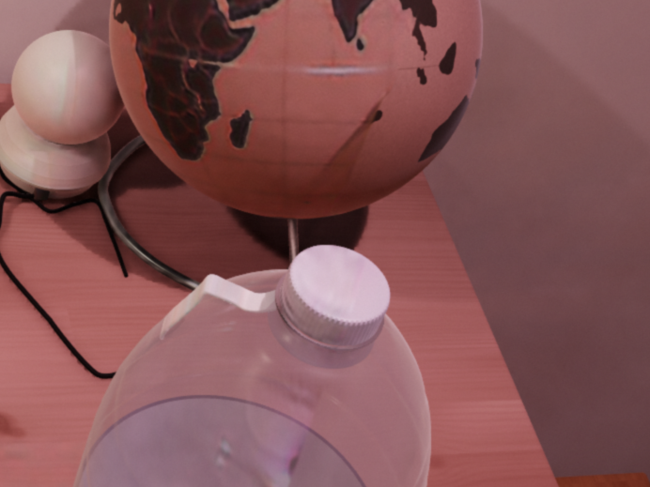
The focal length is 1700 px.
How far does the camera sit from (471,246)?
5.139ft

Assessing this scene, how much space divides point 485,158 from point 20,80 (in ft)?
1.588

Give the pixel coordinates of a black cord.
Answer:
(38, 204)

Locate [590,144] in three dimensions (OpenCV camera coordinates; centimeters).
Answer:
(23.6, -8.8, 150.5)

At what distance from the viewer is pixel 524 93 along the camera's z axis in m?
1.431

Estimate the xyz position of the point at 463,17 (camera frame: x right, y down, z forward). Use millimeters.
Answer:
(87, -142, 1068)

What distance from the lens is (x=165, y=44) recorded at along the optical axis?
1.038 meters

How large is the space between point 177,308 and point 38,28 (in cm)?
57.6

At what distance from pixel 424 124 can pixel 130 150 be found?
0.271 meters

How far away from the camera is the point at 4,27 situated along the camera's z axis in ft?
4.034

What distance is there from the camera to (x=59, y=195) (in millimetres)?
1188

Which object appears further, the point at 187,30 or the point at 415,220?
the point at 415,220

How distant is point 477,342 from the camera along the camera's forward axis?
48.17 inches

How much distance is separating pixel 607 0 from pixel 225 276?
1.356 ft

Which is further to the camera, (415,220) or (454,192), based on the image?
(454,192)

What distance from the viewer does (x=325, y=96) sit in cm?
102.1

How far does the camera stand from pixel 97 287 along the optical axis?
1148 millimetres

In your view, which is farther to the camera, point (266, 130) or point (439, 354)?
point (439, 354)
